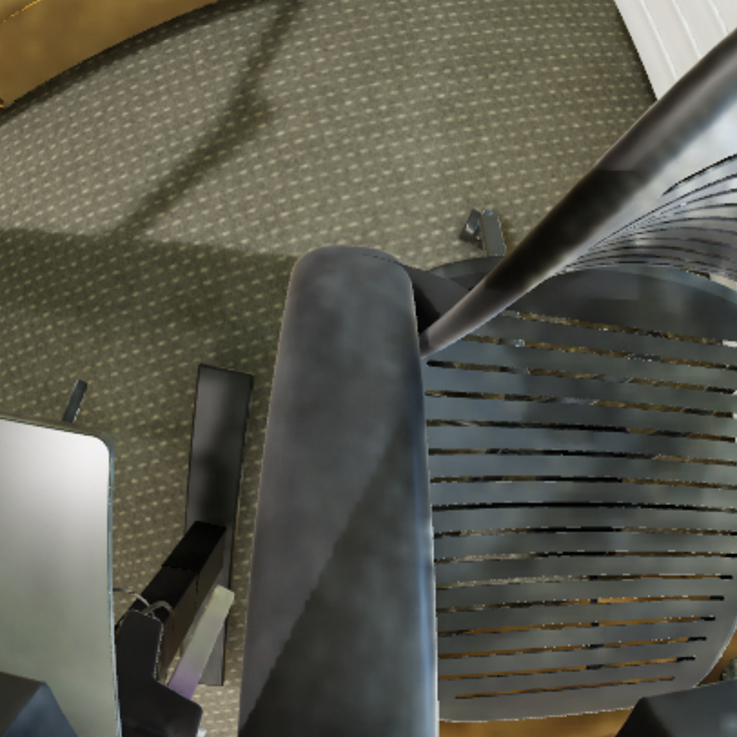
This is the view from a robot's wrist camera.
Figure out whether the surface at [545, 209] or the surface at [583, 536] is nearer the camera.
the surface at [583, 536]

Can you tell how far the surface at [610, 411] is from the camera?
0.502 meters

Which has the larger depth value, the surface at [483, 423] or the surface at [31, 483]?
the surface at [483, 423]

